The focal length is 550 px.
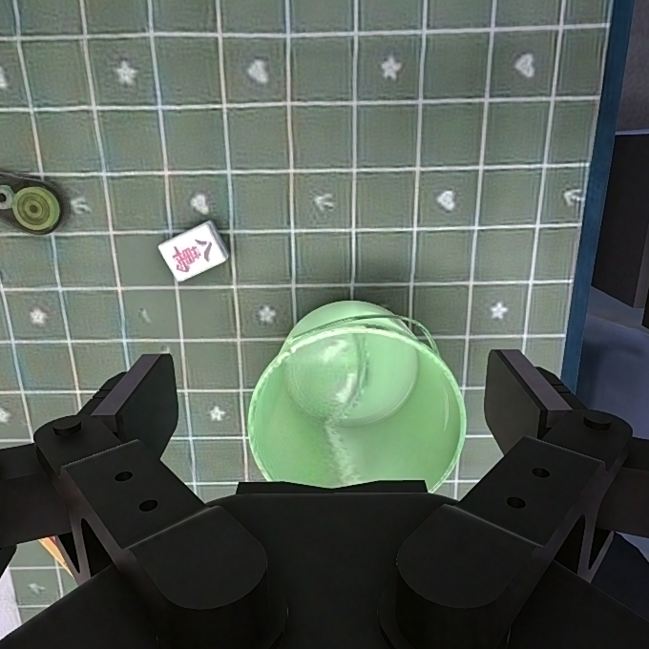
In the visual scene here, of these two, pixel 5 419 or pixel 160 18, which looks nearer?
pixel 160 18

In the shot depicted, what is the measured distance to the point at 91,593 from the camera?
2.68 inches

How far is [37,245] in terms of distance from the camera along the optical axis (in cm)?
44.6

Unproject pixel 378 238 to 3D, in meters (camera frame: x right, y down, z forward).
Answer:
(0.044, -0.070, 0.443)

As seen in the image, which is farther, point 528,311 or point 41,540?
point 41,540

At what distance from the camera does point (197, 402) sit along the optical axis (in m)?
0.49

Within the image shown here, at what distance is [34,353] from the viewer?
0.48m

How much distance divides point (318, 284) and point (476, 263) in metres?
0.13

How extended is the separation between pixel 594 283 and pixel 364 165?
0.877 ft

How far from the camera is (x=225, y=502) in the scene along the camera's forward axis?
85 mm

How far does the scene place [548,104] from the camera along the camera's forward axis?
41.2 cm

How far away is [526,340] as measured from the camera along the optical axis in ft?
1.54

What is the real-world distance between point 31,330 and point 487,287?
388 millimetres

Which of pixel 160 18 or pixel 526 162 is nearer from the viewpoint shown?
pixel 160 18

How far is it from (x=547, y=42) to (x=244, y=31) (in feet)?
0.72

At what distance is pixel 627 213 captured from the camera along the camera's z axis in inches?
18.58

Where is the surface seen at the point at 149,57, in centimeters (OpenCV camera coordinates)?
(-12.9, -19.6, 40.2)
